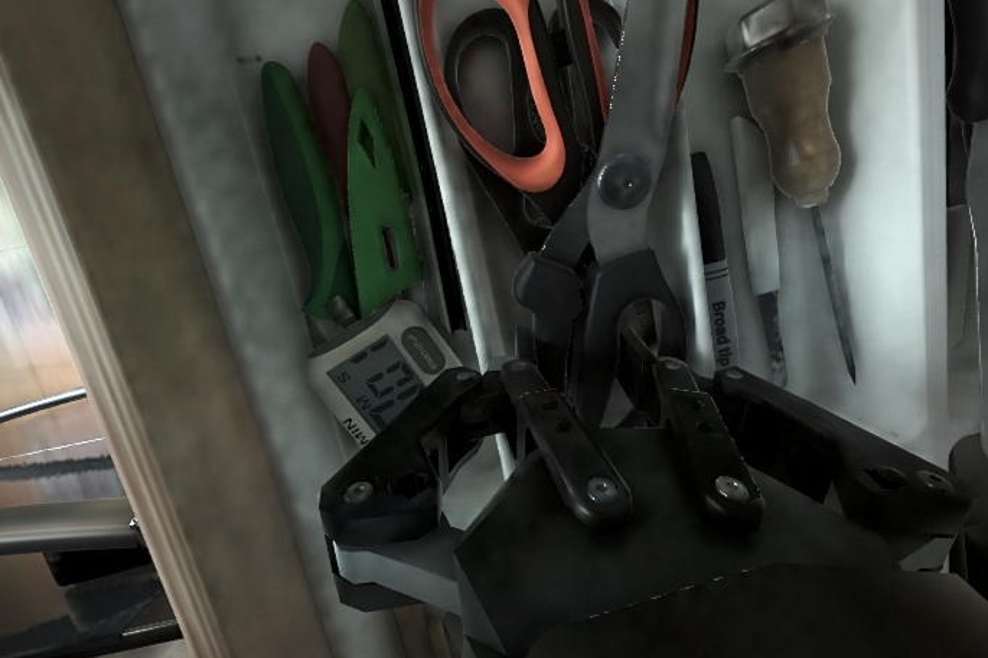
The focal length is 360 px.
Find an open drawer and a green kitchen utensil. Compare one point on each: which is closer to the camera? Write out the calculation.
Open drawer: pixel (95, 233), depth ~ 10.2 cm
Green kitchen utensil: pixel (372, 209), depth ~ 16.8 cm
Compare the depths: 10.2 < 16.8
Answer: open drawer
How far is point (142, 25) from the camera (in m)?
0.124
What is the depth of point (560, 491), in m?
0.073
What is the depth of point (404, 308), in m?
0.167
